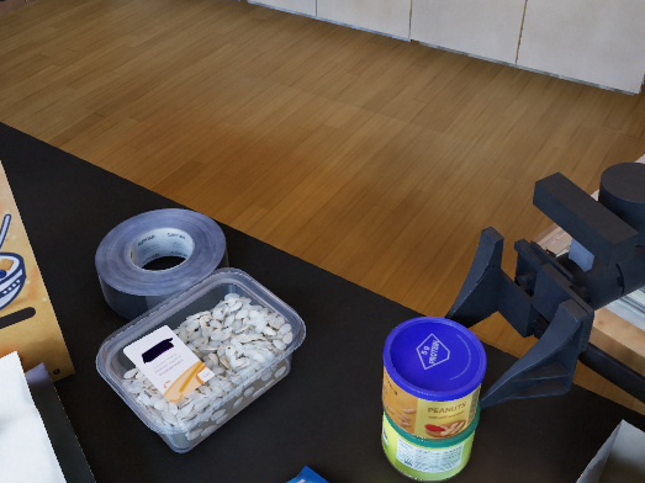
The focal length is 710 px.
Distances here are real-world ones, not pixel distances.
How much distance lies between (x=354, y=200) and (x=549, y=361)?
156.4 cm

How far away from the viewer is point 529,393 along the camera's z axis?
0.631 m

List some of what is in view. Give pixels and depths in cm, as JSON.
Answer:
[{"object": "can", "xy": [419, 419], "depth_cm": 61.4}]

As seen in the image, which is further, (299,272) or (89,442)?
(299,272)

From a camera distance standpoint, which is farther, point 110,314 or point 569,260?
point 110,314

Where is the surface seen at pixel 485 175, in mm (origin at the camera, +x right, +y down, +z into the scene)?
(511, -211, 2248)

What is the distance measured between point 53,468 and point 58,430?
3.33 inches

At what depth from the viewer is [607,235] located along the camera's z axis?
55.8 cm

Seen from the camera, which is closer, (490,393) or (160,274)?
(490,393)

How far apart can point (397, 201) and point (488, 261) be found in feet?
4.995

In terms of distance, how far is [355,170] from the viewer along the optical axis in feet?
7.475

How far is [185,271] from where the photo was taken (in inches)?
32.07

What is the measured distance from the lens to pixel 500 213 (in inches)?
82.94

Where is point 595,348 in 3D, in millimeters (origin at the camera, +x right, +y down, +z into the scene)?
(319, 124, 856)

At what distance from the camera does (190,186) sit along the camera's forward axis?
2229mm

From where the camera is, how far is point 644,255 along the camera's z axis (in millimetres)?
641

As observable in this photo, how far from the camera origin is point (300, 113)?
100.10 inches

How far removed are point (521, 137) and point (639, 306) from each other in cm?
167.2
